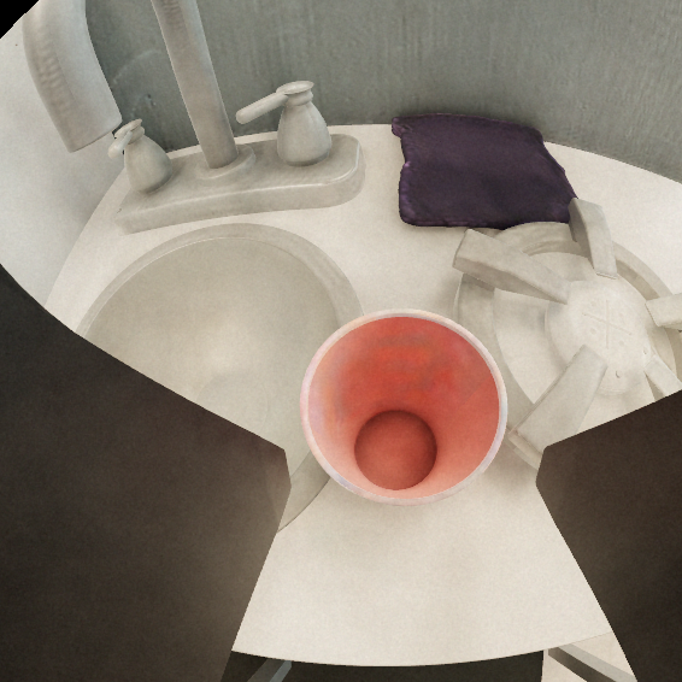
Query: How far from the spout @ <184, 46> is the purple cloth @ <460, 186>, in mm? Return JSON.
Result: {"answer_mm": 154}
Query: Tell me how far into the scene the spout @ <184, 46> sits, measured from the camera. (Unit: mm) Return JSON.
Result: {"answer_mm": 114}
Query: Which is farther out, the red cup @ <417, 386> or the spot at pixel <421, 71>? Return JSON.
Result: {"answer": "spot at pixel <421, 71>"}
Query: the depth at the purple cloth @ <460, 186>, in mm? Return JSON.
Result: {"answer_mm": 170}
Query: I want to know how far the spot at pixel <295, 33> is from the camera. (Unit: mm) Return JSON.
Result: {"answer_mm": 167}
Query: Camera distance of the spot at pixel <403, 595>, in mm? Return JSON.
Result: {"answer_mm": 94}
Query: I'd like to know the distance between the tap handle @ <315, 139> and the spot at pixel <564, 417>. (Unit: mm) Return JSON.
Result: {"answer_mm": 168}
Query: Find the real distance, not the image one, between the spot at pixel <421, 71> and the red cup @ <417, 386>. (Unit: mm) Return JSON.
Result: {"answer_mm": 209}
